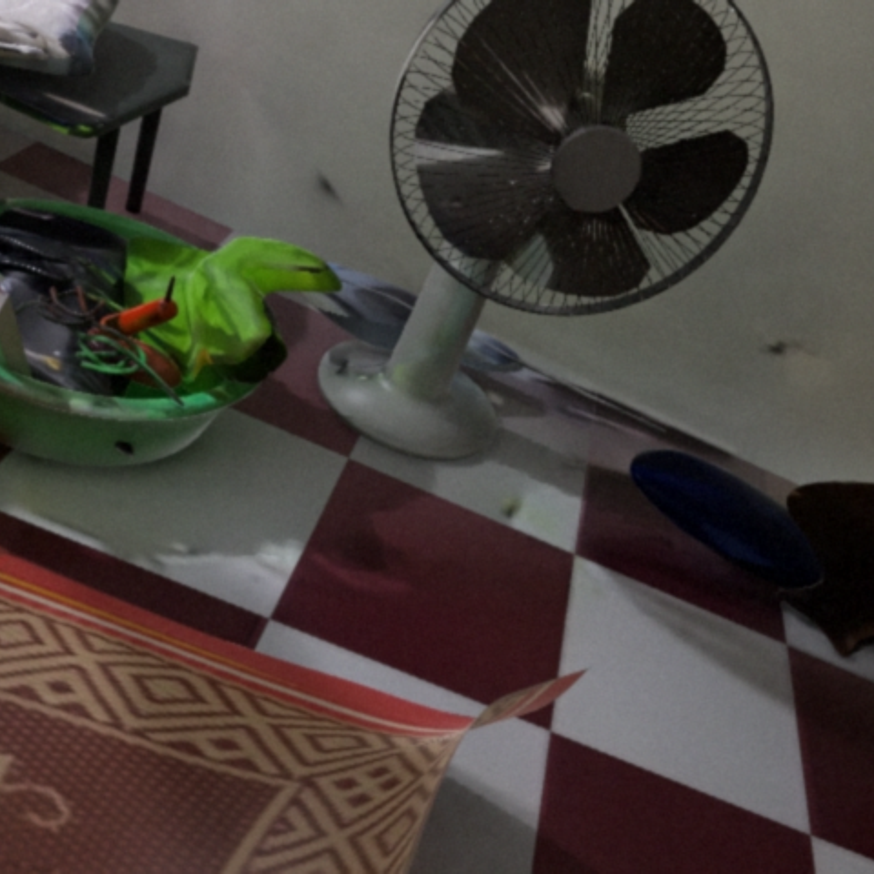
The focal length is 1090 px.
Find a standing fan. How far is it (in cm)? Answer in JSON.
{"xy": [490, 133], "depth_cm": 122.0}
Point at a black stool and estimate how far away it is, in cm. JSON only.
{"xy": [153, 60], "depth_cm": 139.2}
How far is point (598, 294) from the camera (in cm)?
132.5
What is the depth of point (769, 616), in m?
1.49
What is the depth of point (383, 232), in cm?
167.0
